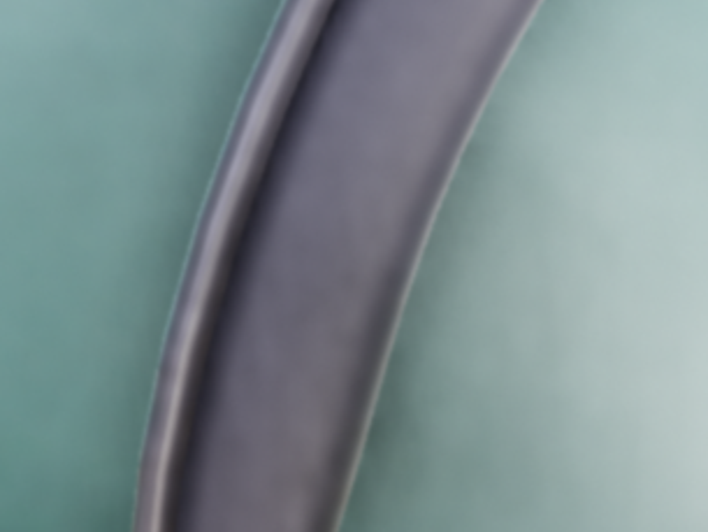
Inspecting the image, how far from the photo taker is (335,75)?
0.089 metres

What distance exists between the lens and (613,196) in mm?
116

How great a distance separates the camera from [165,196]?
4.47 inches

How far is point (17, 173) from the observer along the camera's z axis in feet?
0.369

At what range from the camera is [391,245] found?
89mm

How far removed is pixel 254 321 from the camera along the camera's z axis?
0.089m

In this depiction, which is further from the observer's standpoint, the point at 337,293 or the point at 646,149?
the point at 646,149

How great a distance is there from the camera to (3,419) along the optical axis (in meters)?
0.116

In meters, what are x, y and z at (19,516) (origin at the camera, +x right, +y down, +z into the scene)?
(-0.024, 0.018, 0.117)

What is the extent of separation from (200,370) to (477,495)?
3.5 cm

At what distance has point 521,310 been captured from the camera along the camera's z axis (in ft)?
0.384

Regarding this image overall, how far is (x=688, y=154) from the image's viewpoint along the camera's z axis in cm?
11.6

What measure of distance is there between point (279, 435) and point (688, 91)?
4.3 cm

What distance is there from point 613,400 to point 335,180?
0.127ft

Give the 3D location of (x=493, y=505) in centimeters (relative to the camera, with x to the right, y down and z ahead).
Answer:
(1.0, 1.7, 12.0)

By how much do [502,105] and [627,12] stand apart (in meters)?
0.010

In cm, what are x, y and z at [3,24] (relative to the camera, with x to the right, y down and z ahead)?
(-2.3, -1.6, 11.0)
